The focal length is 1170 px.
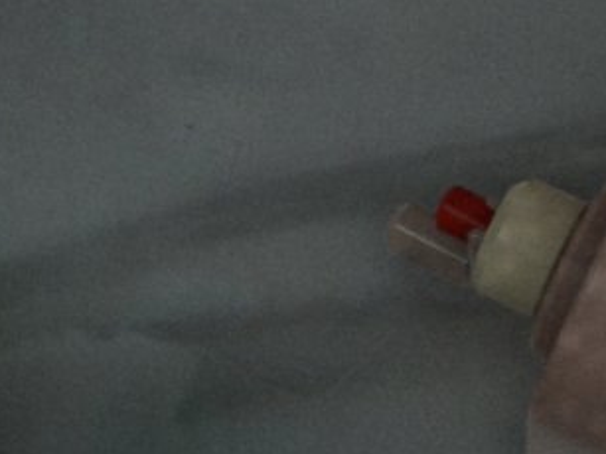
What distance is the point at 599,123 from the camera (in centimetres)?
27.5

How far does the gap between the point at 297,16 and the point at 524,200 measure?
0.371 feet

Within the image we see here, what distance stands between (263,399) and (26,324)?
0.061 metres

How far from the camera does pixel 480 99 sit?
0.921 ft

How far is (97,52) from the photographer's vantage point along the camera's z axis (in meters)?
0.300

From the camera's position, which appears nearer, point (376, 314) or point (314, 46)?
point (376, 314)

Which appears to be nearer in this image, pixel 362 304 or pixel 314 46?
pixel 362 304

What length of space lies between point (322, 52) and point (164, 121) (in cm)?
4.3

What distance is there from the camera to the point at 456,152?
278mm

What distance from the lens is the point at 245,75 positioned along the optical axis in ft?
0.957

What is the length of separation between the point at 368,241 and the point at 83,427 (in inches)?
3.11

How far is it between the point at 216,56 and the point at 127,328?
72 millimetres

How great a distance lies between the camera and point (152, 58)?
297 mm

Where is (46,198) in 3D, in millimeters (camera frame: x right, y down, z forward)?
(-64, -7, 290)

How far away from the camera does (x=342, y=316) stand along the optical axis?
27.0 cm

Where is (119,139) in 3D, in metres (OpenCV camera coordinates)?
(-0.046, -0.022, 0.292)

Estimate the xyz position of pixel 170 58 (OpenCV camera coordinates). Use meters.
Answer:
(-0.034, -0.043, 0.296)

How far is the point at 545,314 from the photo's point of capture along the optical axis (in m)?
0.193

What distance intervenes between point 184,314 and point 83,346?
0.083 ft

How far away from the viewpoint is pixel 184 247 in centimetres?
28.1
